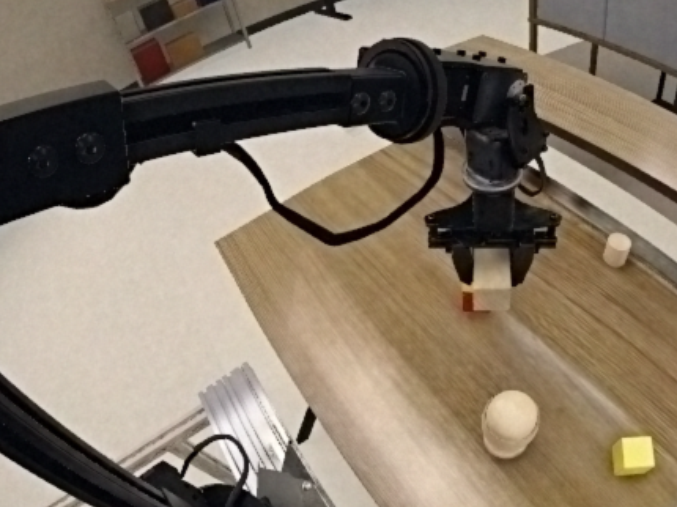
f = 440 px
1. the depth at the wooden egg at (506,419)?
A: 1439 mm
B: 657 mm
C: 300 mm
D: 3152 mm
C
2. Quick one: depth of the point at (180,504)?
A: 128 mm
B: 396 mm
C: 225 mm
C
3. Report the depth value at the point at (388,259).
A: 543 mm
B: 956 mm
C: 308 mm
A
